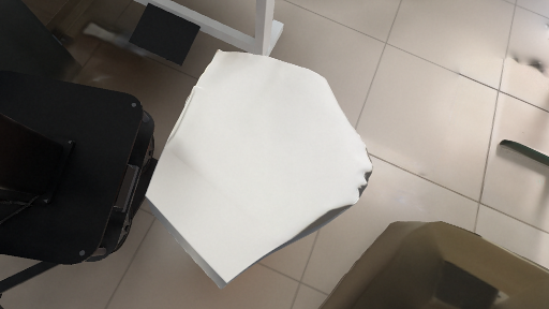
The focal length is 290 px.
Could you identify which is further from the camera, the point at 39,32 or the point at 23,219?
the point at 39,32

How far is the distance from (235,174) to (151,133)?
1.459 ft

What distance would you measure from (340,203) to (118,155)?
60.1 centimetres

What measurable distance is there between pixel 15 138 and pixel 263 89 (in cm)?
54.3

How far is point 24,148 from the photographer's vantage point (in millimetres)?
635

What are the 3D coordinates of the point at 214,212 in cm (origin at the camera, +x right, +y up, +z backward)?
(-12.3, -12.1, -59.3)

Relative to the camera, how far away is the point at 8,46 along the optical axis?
3.097ft

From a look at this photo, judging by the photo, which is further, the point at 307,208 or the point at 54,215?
the point at 54,215

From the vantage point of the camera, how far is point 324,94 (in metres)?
0.701

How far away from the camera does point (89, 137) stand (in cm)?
78.8

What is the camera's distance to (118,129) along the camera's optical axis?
80.2 centimetres

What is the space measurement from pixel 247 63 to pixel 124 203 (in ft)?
1.747

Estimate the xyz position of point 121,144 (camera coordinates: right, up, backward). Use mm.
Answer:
(-423, 28, -791)

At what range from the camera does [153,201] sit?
581 mm

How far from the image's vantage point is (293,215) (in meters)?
0.612

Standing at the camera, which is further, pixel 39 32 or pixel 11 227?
pixel 39 32

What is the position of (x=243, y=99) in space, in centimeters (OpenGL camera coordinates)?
(-7.1, 12.8, -66.2)

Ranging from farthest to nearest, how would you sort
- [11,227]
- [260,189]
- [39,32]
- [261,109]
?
[39,32] > [11,227] > [261,109] > [260,189]

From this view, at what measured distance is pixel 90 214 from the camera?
0.732 m

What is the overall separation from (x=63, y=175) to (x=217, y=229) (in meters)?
0.479

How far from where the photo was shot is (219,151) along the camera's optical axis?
621mm

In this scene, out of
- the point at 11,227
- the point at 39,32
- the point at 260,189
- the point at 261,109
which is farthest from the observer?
the point at 39,32

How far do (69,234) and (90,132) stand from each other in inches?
10.71
